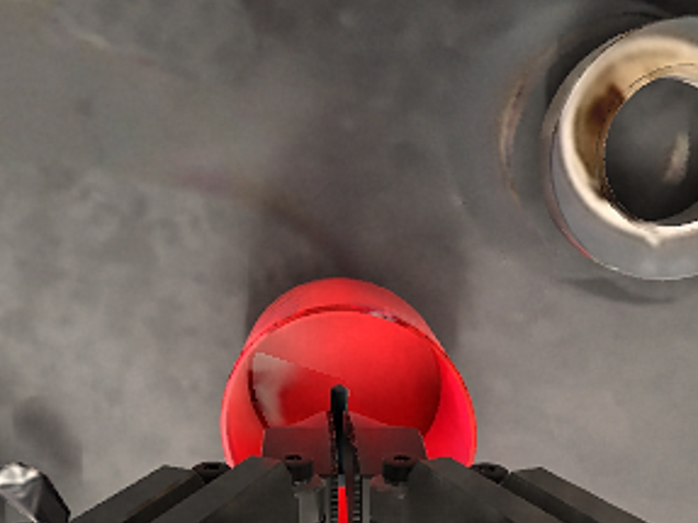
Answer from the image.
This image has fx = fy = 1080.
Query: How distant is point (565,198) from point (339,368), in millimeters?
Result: Approximately 71 millimeters.
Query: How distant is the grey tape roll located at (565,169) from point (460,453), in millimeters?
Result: Approximately 70 millimeters.
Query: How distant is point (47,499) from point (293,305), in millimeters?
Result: Approximately 83 millimeters.
